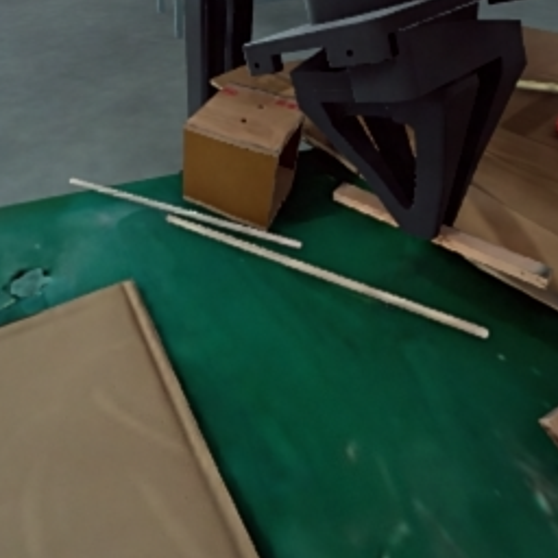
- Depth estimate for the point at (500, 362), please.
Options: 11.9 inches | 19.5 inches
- 11.9 inches
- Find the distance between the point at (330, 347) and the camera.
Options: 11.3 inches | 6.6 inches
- 11.3 inches
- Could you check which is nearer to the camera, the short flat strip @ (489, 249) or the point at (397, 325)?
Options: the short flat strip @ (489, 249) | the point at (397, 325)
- the short flat strip @ (489, 249)
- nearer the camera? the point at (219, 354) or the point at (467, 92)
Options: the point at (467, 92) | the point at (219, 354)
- the point at (467, 92)
